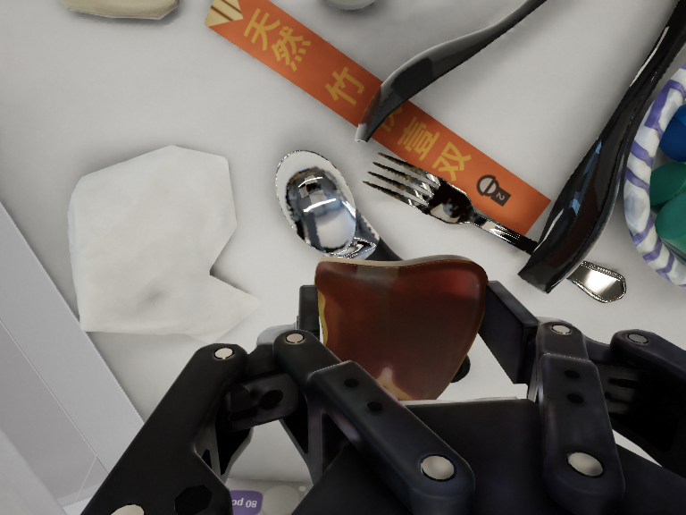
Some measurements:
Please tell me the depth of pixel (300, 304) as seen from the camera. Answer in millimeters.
I'd say 145 millimeters.

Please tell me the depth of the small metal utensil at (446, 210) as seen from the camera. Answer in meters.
0.267 meters.

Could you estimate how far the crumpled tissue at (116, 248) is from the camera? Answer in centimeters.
Estimated at 21.7 centimeters.

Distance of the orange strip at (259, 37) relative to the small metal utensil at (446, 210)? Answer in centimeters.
Just about 14.4 centimeters.

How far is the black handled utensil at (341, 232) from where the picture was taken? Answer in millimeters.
About 254 millimeters from the camera.

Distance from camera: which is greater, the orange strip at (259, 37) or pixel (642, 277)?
Farther: pixel (642, 277)

